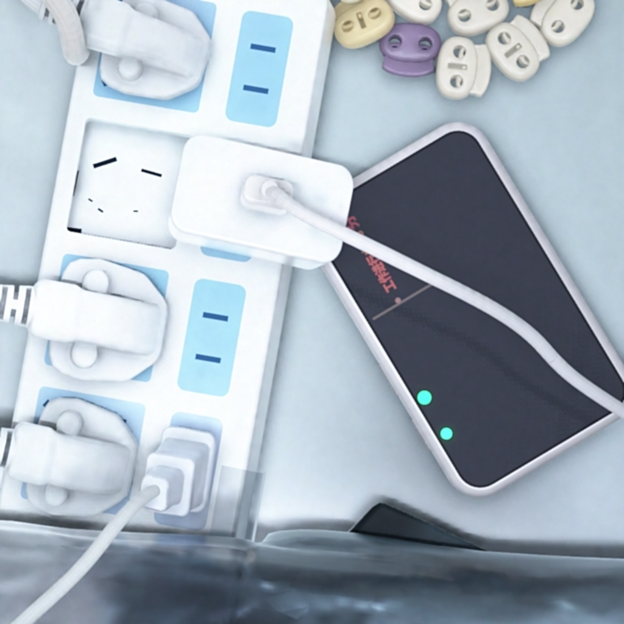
[request] What distance separates the white cables near (61, 11) from the camera?
[A] 571mm
[B] 937mm
[reply] A
[request] Can you estimate how far the white cables near (61, 11) is from the white cord lock near (478, 81)?
[A] 141mm
[B] 42mm
[C] 77mm
[D] 259mm
[reply] A
[request] Before I pick it up, is the white cord lock near (478, 81) wider than 34mm?
[A] Yes
[B] No
[reply] B
[request] depth from camera for the white cord lock near (478, 81)
[A] 1226mm
[B] 639mm
[C] 2350mm
[D] 4506mm
[reply] B
